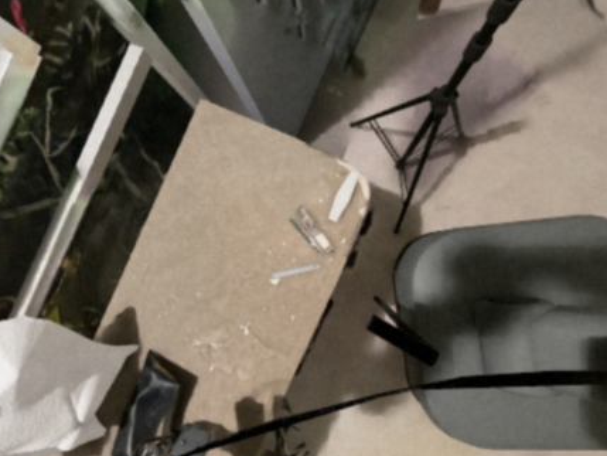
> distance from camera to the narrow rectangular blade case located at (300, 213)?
495 mm.
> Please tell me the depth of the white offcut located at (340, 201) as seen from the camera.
488 mm.
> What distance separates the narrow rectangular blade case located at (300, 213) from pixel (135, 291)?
349 mm.
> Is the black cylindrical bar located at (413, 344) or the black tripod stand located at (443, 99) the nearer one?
The black cylindrical bar.
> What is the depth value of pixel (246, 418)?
473 mm.
